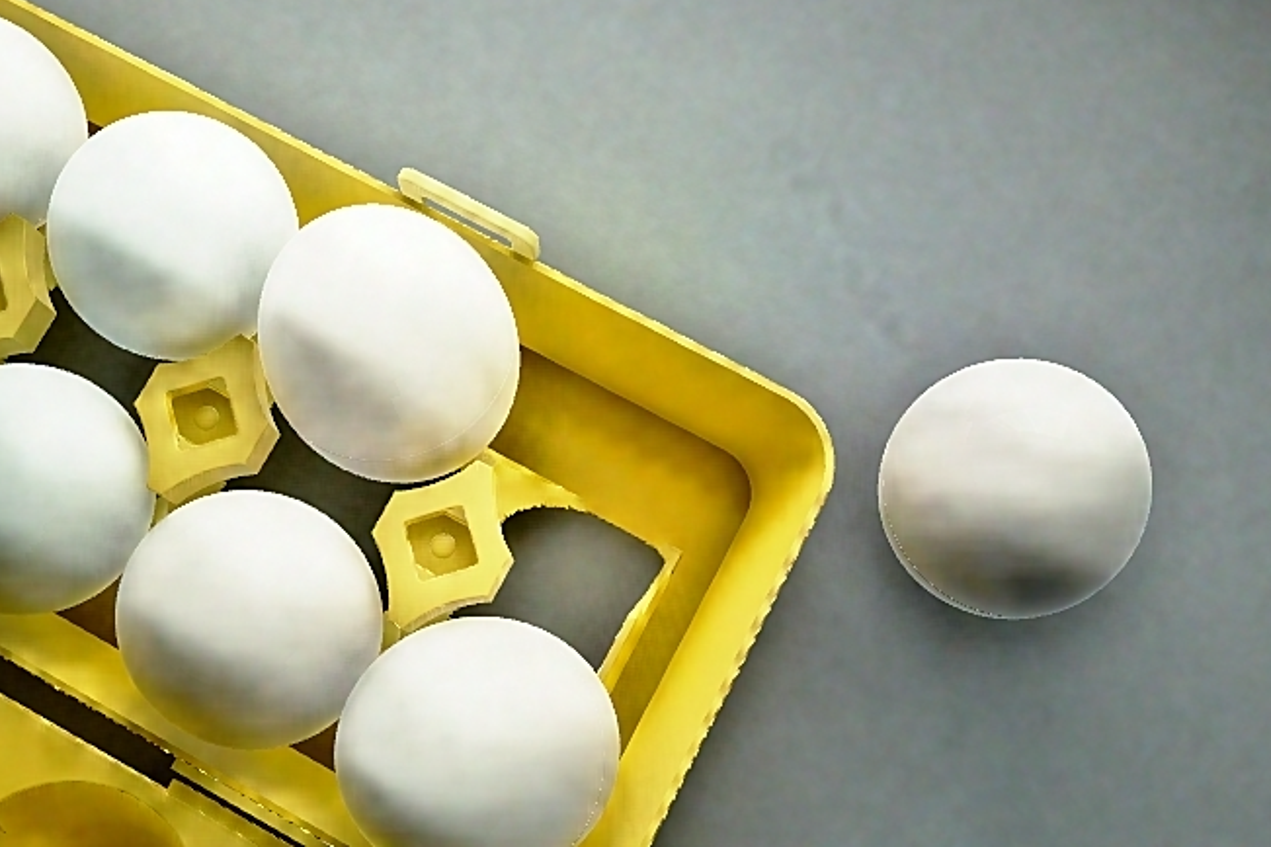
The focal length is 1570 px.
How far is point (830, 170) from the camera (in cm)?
28.9
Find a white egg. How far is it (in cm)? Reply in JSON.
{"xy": [358, 283], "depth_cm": 22.4}
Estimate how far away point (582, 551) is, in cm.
27.4
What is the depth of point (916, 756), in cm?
26.4
